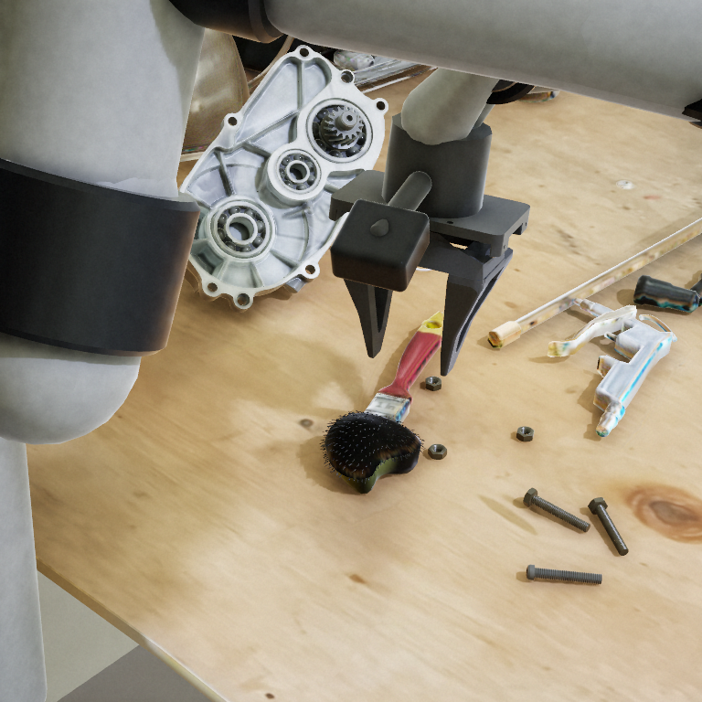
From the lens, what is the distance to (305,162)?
4.006 ft

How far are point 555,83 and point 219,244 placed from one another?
56.3 cm

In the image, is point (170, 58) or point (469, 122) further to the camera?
point (469, 122)

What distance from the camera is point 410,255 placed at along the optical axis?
923 millimetres

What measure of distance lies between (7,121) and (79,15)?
0.048 m

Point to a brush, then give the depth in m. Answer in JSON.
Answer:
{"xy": [353, 448], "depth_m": 1.029}

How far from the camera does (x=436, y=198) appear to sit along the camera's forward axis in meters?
0.986

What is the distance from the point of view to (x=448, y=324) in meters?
1.014

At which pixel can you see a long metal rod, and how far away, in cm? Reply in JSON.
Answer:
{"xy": [503, 339], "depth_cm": 115.6}

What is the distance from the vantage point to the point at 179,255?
0.690 metres

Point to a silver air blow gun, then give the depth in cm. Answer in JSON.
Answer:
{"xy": [632, 346], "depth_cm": 114.9}

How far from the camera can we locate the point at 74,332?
2.181 ft

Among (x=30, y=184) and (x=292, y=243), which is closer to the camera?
(x=30, y=184)

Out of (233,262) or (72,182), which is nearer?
(72,182)

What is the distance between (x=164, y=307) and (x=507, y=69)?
160 millimetres

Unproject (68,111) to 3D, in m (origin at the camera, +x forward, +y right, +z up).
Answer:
(0.658, -0.104, 0.088)

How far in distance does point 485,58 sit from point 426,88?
31.5 centimetres

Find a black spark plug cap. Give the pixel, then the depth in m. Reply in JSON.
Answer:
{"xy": [682, 297], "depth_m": 1.199}

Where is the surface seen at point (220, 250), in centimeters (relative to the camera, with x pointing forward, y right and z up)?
(119.4, -8.7, 6.7)

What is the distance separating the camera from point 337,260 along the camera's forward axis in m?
0.929

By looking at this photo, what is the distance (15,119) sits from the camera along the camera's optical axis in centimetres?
66.3

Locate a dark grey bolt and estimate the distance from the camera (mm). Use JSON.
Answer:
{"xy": [597, 505], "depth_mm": 1022}
